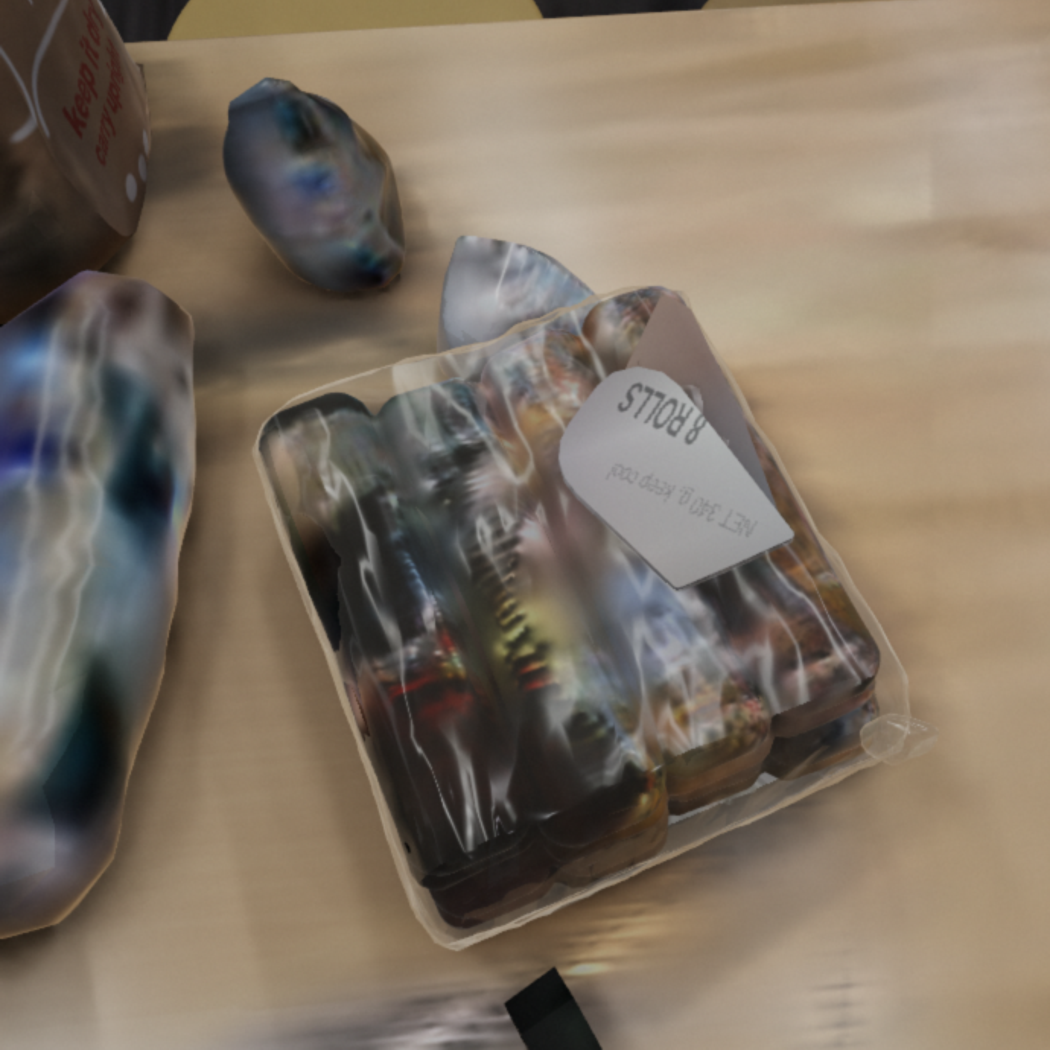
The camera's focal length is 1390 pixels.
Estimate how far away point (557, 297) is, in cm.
59.3
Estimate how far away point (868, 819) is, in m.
0.552
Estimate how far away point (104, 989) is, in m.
0.515
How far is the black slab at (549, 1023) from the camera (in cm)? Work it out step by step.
True size ≈ 2.3 cm
Opposite edges: (522, 1039), (579, 1007)
Size in the image = sqrt((579 - 522)^2 + (1039 - 1007)^2) = 65 px
Distance = focal length * true size / size in the image = 1390 * 2.3 / 65 = 49.2 cm
